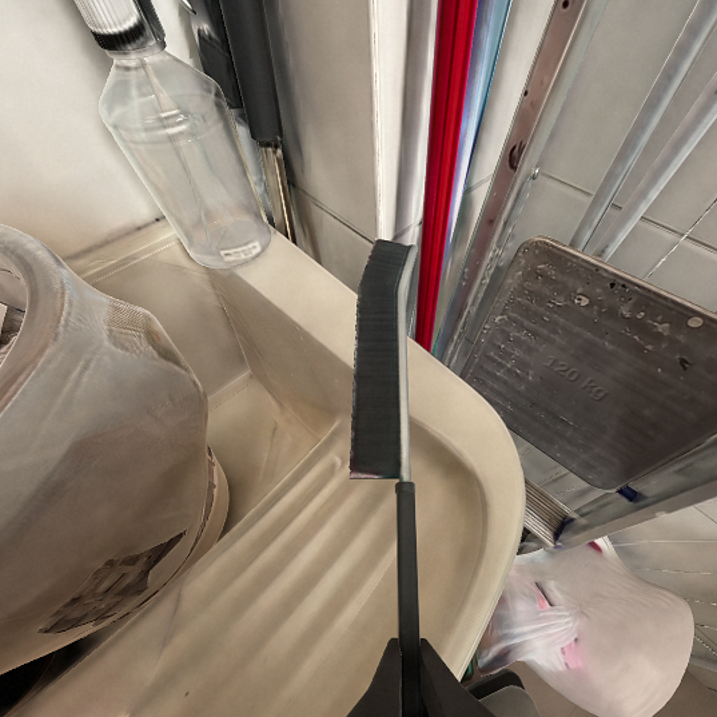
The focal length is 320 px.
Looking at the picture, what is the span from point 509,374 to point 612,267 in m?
0.17

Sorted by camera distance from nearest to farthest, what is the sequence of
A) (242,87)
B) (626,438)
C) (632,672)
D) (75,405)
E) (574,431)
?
(75,405), (242,87), (626,438), (574,431), (632,672)

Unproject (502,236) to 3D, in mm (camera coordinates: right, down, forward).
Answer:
(147, -119, 321)

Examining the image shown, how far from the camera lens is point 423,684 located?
8.1cm

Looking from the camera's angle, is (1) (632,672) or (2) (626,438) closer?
(2) (626,438)

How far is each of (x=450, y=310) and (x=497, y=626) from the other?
0.59m

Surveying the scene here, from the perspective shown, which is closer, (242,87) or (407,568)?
(407,568)

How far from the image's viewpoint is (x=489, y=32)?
0.720 feet

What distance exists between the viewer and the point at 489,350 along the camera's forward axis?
43.0 cm

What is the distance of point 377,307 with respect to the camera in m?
0.16

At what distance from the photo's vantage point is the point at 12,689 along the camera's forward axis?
0.29m

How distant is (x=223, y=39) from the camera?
265 mm

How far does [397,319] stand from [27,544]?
0.19 metres

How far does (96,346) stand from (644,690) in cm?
87.4

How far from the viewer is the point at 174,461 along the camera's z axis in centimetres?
23.1

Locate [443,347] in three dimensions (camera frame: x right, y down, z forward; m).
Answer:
(0.123, -0.012, 0.440)

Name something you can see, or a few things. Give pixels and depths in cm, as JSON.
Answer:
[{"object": "black handle", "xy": [234, 2], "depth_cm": 23.5}, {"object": "metal step ladder", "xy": [618, 357], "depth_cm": 31.5}, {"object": "clear spray bottle", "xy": [170, 124], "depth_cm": 22.5}]

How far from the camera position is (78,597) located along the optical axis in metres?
0.21
